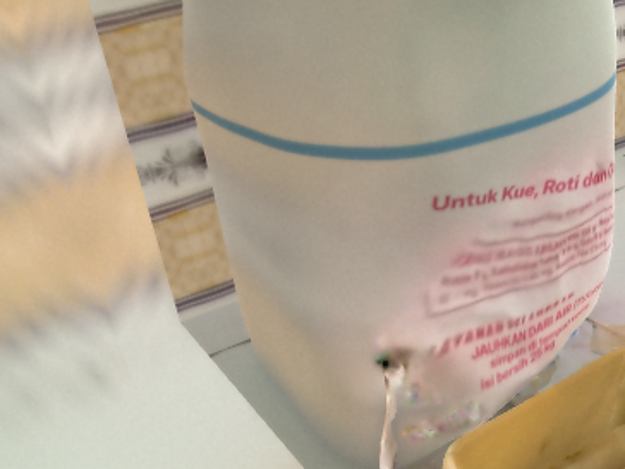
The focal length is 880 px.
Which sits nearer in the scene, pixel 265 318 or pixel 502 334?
pixel 502 334

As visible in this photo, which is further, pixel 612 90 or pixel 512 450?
pixel 612 90

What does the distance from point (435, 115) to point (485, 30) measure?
0.05m

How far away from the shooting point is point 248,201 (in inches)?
24.72

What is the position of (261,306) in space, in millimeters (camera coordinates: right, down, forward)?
(-38, 55, 678)

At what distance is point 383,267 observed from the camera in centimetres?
54.3

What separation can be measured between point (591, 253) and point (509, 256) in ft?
0.25

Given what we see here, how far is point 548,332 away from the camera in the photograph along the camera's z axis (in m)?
0.59

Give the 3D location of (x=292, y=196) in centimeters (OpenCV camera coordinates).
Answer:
(-1.2, -2.4, 56.5)

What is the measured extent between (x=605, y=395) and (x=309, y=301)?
197 mm

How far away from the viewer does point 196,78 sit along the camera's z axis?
2.098 ft

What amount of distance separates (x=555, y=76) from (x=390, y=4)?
0.11 m

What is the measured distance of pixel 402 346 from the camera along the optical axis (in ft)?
1.80

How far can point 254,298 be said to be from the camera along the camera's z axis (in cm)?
68.9

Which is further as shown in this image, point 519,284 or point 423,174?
point 519,284

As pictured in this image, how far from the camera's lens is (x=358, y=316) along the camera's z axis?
55.3cm

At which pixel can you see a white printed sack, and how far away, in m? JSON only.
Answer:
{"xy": [488, 210], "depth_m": 0.539}

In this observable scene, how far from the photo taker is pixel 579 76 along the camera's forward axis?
0.52 metres

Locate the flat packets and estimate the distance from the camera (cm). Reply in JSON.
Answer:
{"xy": [618, 442], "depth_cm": 49.1}
